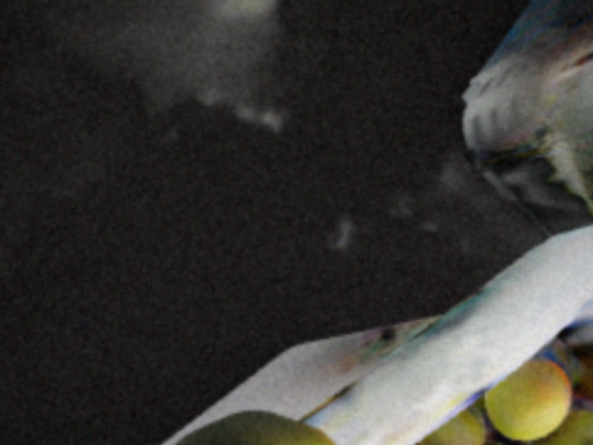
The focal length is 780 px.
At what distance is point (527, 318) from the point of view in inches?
8.34

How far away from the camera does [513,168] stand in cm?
44.4

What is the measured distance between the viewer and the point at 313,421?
19.3 cm

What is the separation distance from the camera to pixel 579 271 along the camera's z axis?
0.219m

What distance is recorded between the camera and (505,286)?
0.703ft

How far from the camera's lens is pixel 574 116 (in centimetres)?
36.8

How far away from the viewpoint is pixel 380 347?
0.985ft

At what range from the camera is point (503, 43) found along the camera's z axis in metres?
0.477

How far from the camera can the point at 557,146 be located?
15.37 inches
